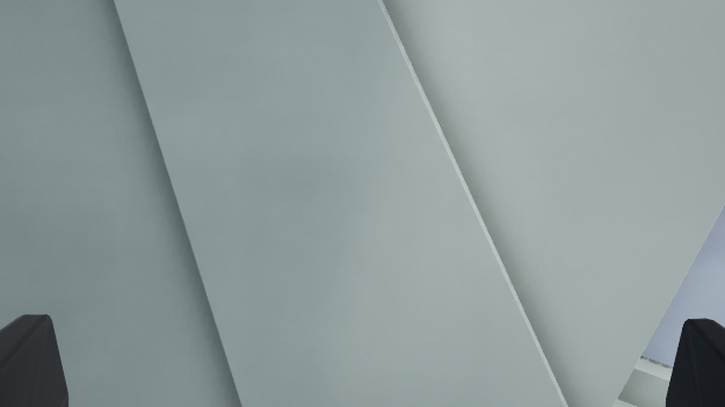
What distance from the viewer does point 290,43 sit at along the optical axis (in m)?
0.192

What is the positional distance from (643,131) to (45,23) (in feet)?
0.374

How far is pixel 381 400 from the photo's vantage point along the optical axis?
0.224m

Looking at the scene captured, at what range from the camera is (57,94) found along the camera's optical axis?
0.206m

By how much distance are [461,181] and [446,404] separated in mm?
52

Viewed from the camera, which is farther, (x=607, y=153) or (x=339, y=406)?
(x=339, y=406)

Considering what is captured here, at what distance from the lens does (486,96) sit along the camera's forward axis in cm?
19.8

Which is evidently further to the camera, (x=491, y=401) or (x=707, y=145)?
(x=491, y=401)

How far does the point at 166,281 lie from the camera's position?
0.223 meters

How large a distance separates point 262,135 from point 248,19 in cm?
2.2

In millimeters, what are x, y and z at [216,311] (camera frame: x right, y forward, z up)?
(-30, 218, -22)

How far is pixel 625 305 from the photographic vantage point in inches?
8.46

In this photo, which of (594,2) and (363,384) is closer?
(594,2)

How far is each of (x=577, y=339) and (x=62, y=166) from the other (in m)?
0.111

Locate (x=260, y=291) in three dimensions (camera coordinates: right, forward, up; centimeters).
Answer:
(-2.1, 21.5, -1.8)

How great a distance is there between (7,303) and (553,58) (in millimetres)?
127

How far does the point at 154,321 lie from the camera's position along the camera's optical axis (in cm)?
22.8

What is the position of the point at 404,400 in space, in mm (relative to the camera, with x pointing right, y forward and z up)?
(9, 223, -42)

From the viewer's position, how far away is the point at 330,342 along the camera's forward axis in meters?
0.219

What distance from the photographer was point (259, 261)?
0.212m

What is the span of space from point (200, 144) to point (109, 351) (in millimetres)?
59
